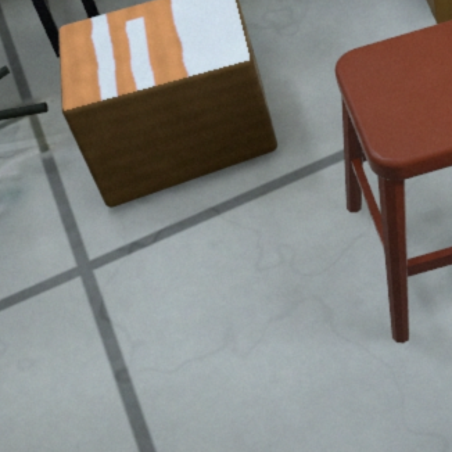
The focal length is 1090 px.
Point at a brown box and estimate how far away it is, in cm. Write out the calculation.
Position in the image: (158, 68)
Endpoints: (66, 122), (258, 67)
Size in the image = √((258 − 66)² + (122 − 67)²) = 200 px
Actual size ≈ 42.1 cm
Depth = focal length × actual size / size in the image = 1090 × 42.1 / 200 = 229.4 cm
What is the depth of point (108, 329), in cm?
227.0
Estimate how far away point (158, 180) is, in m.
2.48
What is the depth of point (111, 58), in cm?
237.1
